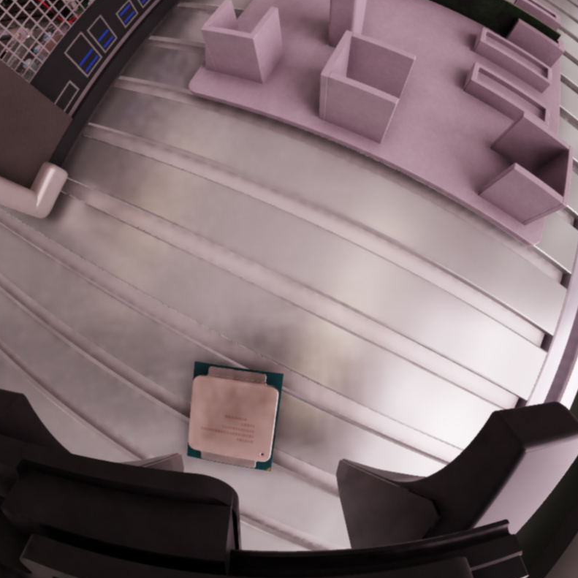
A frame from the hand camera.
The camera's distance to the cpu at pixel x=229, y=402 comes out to 15.8 centimeters.
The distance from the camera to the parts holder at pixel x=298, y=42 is 17.3 centimeters.
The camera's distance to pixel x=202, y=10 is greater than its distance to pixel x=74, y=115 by 3.3 centimeters.
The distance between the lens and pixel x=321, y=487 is 15.9 centimeters.
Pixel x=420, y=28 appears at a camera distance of 17.1 centimeters.
